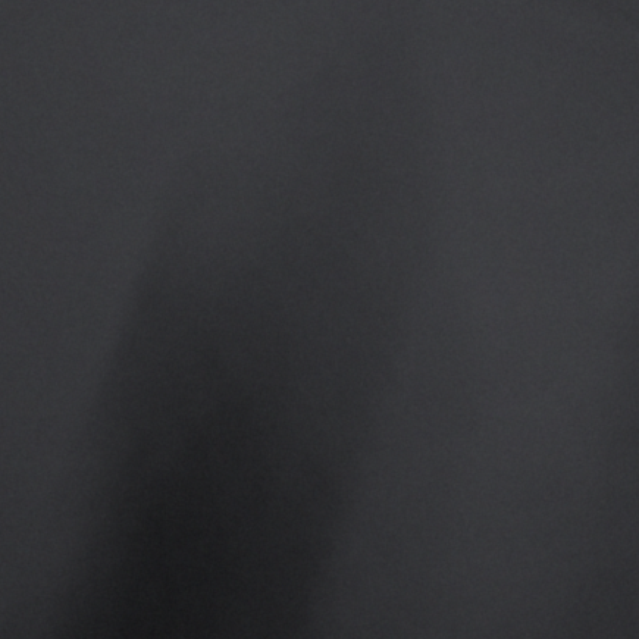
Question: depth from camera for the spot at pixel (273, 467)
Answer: around 147 millimetres

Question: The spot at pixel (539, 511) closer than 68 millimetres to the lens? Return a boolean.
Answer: false

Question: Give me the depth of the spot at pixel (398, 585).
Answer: around 144 millimetres

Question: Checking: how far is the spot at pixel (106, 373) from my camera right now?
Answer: around 147 millimetres

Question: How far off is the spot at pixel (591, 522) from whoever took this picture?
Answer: around 151 millimetres

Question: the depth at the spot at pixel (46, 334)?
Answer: around 147 millimetres

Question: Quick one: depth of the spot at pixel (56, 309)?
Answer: around 148 millimetres

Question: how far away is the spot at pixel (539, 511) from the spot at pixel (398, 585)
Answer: around 23 millimetres

